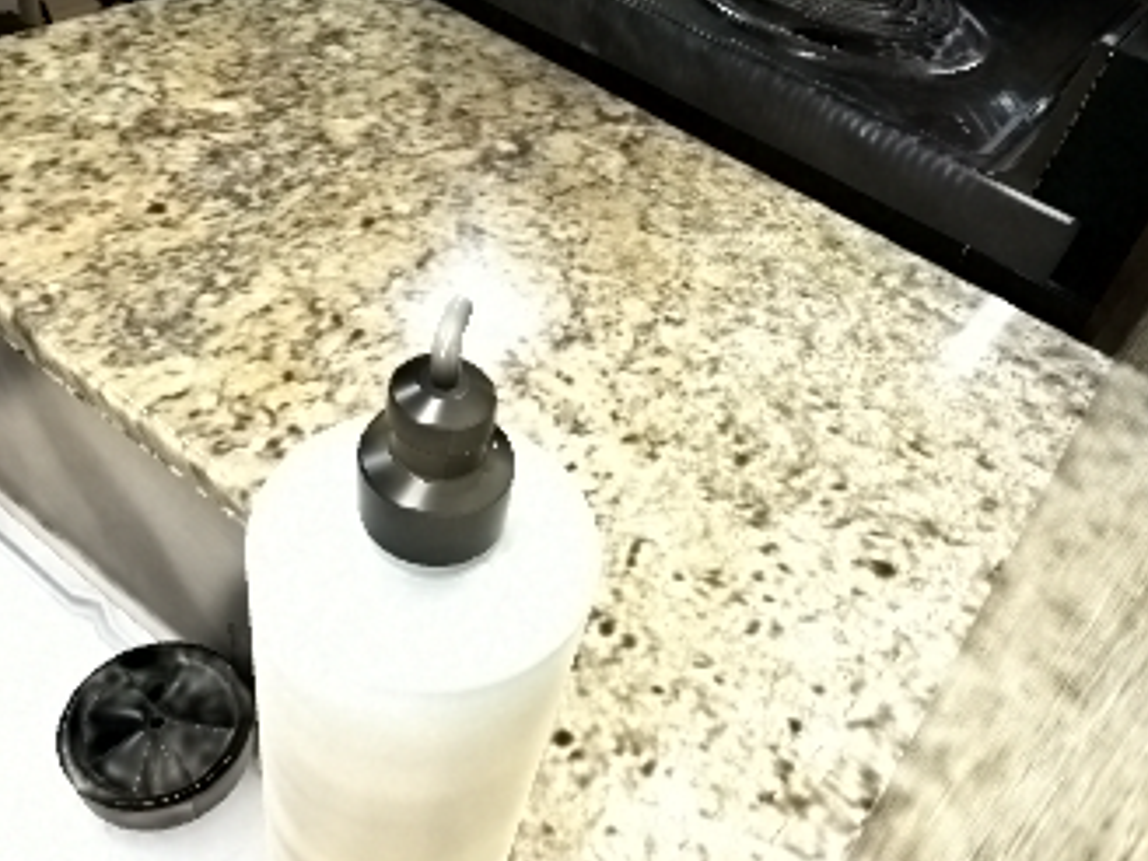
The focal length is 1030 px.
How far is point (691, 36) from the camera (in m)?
0.634
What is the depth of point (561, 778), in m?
0.340
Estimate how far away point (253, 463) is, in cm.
40.7
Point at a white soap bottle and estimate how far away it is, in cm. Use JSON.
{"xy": [421, 684], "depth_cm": 16.0}
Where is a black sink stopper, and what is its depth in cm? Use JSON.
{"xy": [190, 775], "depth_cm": 45.2}
